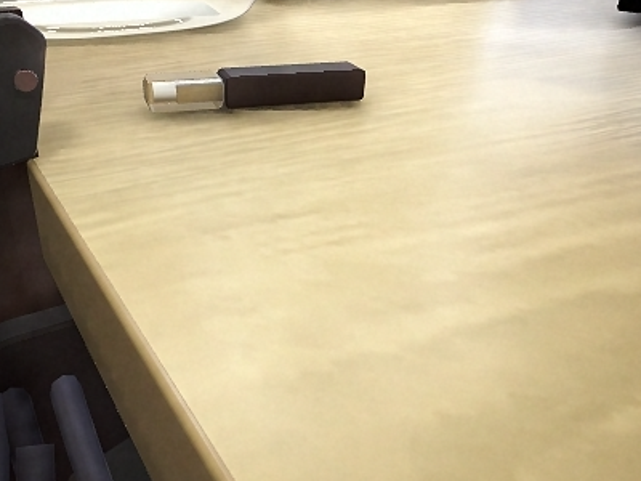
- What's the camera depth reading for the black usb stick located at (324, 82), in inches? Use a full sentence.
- From the lens, the black usb stick located at (324, 82) is about 7.3 inches away.
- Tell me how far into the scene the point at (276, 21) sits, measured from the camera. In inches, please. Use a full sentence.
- From the look of it, the point at (276, 21) is 12.3 inches from the camera.
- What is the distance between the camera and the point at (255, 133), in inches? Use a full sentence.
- The point at (255, 133) has a depth from the camera of 6.5 inches.
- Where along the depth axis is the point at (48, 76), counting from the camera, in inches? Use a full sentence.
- The distance between the lens and the point at (48, 76) is 8.4 inches.
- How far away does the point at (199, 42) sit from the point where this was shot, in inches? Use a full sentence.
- Seen from the camera, the point at (199, 42) lies at a depth of 10.5 inches.
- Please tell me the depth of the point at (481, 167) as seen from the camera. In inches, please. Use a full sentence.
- The camera sees the point at (481, 167) at a depth of 5.9 inches.
